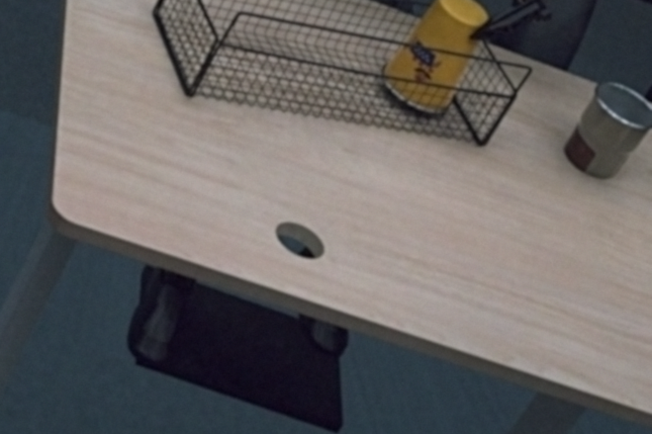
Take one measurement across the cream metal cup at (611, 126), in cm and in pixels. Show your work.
Actual span: about 10.9 cm
Edges: (586, 174), (632, 90)
Span in the image = sqrt((632 - 586)^2 + (174 - 90)^2) = 96 px
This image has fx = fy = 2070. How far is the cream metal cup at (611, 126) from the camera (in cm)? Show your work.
Distance from the camera = focal length * actual span / span in the image = 2070 * 10.9 / 96 = 235.0 cm
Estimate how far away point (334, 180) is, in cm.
209.2
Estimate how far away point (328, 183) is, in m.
2.08
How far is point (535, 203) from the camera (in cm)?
221.5
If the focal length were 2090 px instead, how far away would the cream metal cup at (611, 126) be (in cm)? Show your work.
Distance from the camera = focal length * actual span / span in the image = 2090 * 10.9 / 96 = 237.3 cm
